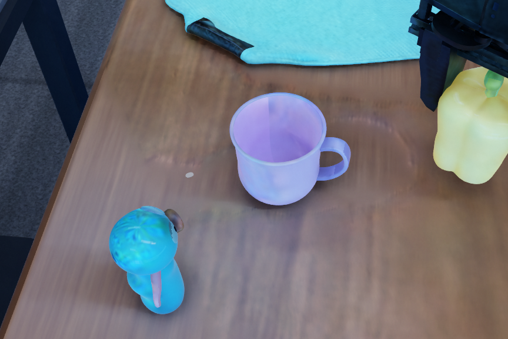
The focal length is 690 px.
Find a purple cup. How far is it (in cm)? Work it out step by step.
Position in the image: (261, 142)
Edge pixels: (255, 97), (310, 190)
Apparent size = √((310 − 255)² + (190 − 97)²) = 108 px
Actual size ≈ 6.1 cm
Distance = focal length × actual size ÷ apparent size = 690 × 6.1 ÷ 108 = 39.0 cm
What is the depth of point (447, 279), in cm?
37.0
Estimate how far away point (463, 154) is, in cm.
36.5
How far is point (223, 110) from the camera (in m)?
0.446
